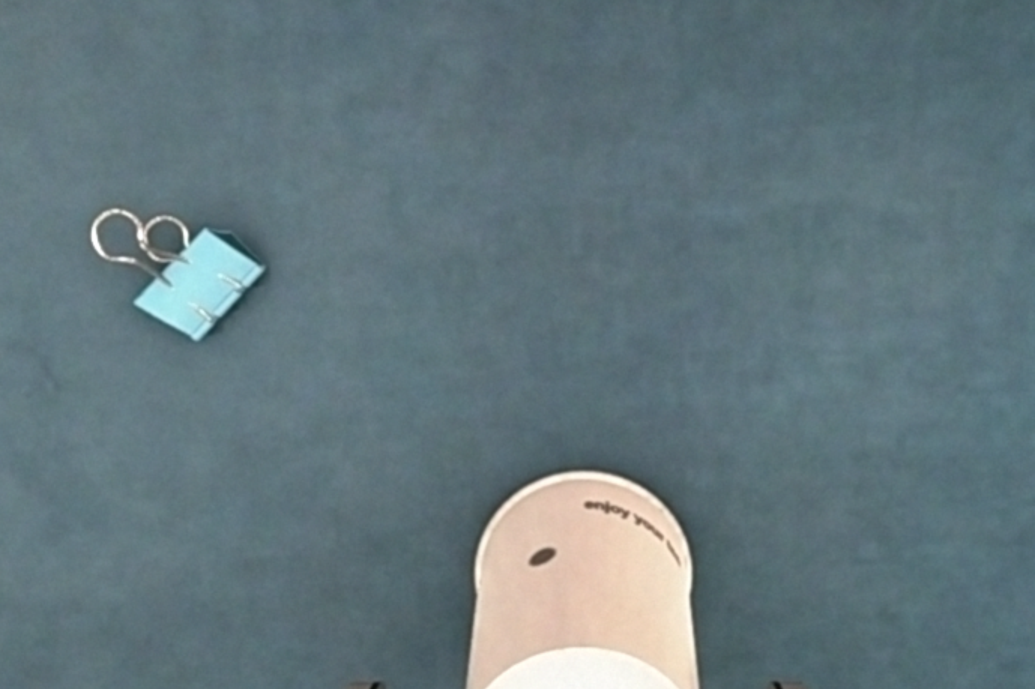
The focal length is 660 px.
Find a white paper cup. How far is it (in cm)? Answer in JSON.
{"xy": [550, 622], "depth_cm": 14.9}
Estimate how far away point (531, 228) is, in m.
0.214
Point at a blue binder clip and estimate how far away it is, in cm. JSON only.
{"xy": [209, 285], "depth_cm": 20.7}
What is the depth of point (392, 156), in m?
0.210
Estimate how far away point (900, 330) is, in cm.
21.8
